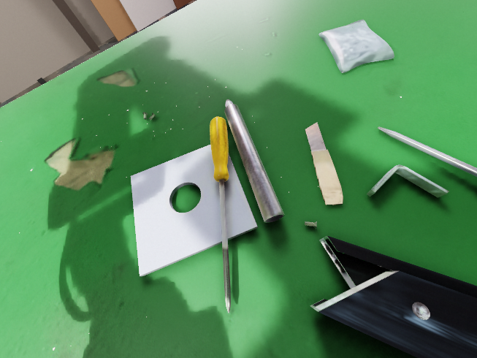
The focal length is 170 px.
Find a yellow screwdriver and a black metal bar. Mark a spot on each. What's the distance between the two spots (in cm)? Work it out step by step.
Yellow screwdriver: at (217, 155), depth ≈ 18.5 cm
Black metal bar: at (391, 302), depth ≈ 10.9 cm
Gap in the image plane ≈ 15.7 cm
Depth gap = 18.5 - 10.9 = 7.6 cm
Total distance = sqrt(gap in the image plane^2 + depth gap^2) = sqrt(15.7^2 + 7.6^2) = 17.4 cm
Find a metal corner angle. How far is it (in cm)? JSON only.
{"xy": [425, 182], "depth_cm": 15.6}
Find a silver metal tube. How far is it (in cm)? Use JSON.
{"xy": [266, 206], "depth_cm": 15.8}
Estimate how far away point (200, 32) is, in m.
0.369
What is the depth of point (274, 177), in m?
0.191
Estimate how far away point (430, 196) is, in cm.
15.9
